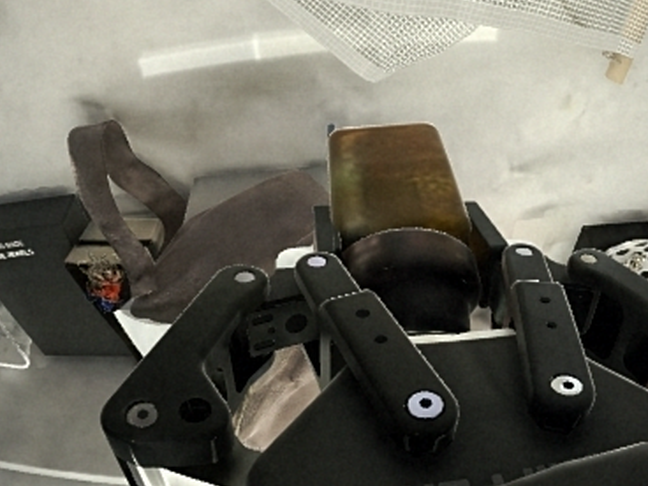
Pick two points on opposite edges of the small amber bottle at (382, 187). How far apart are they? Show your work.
True size ≈ 4.2 cm
Edge pixels: (329, 190), (457, 183)
Size in the image = √((457 - 329)² + (190 - 183)²) = 128 px
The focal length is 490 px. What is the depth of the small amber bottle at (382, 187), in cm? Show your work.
Depth = focal length × true size / size in the image = 490 × 4.2 / 128 = 16.1 cm
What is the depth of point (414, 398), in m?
0.073
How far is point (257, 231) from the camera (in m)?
0.244
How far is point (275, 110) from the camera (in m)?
0.285
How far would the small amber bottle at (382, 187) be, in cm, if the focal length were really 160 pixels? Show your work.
Depth = focal length × true size / size in the image = 160 × 4.2 / 128 = 5.2 cm
